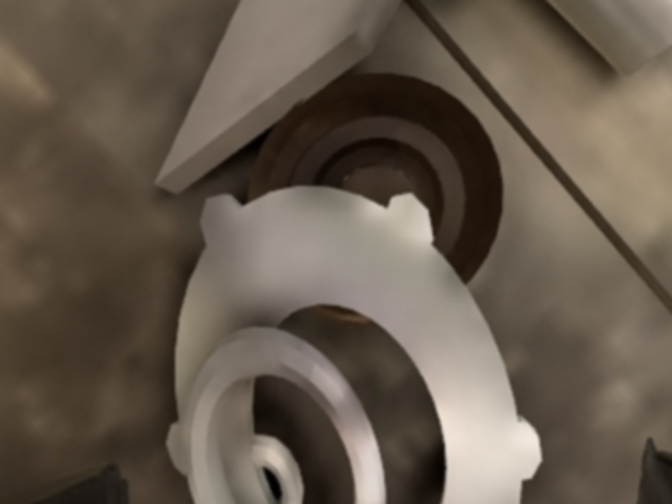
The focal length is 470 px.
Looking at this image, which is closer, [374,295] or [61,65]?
[374,295]

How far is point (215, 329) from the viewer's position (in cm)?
9.4

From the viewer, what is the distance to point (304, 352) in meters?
0.084

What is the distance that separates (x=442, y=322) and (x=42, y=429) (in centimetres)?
9.4

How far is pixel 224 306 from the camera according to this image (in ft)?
0.306

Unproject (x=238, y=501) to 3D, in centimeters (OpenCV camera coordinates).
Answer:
(-2.0, 5.3, 10.1)

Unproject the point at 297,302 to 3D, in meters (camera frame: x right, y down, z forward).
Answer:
(-0.007, 0.010, 0.091)

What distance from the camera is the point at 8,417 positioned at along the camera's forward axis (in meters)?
0.114

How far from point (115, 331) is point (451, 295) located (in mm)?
75

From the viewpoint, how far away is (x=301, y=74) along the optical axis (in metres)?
0.087

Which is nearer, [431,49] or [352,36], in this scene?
[352,36]

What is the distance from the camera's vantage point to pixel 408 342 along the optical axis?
8.9 centimetres

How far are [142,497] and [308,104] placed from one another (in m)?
0.096

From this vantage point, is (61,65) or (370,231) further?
(61,65)

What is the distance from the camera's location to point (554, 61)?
0.101 m

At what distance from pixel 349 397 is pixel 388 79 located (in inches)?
2.45

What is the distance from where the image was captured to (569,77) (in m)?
0.101
